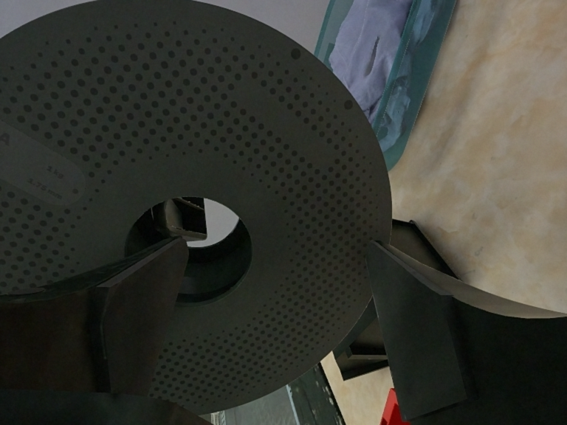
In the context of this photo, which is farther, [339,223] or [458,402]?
[339,223]

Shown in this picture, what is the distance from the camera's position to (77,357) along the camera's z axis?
0.249ft

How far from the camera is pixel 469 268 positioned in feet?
1.060

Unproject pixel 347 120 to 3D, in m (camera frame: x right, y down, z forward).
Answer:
(0.028, -0.040, 0.136)

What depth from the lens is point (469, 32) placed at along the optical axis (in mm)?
381

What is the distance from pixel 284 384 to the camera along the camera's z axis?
179 mm

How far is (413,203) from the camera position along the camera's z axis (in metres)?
0.409

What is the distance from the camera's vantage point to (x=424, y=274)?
0.097 metres

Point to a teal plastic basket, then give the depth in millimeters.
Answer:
[427,40], 388 millimeters

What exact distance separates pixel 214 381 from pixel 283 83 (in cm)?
15.4

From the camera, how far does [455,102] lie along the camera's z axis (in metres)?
0.380

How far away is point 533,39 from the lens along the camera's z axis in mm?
310

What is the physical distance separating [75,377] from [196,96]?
0.097 metres

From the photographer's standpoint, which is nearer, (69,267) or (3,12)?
(69,267)

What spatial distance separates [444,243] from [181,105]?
33.5cm

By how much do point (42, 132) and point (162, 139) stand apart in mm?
41

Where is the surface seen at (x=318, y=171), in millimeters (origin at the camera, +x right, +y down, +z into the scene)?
(16, -19, 141)

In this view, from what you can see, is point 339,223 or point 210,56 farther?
point 339,223
